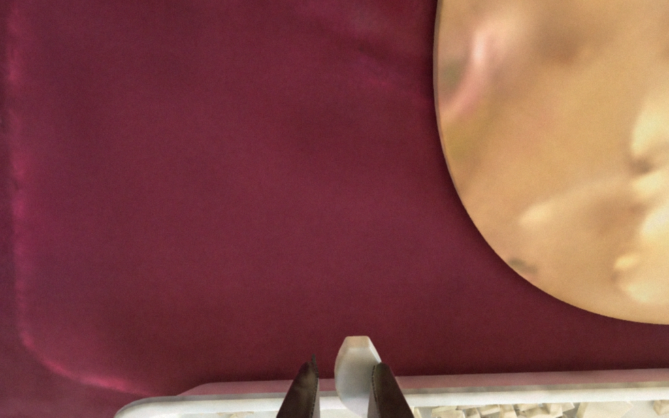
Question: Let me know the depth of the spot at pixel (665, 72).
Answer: 95mm

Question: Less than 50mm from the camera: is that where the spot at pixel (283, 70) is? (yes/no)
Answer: No

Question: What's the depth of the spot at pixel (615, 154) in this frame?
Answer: 105mm

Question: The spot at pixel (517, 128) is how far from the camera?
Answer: 101mm

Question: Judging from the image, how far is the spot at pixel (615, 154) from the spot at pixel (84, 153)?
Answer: 154mm

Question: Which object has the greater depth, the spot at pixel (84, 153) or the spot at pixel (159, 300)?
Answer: The spot at pixel (159, 300)

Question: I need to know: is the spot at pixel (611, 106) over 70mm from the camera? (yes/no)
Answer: Yes

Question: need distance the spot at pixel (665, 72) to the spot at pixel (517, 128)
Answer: 37mm

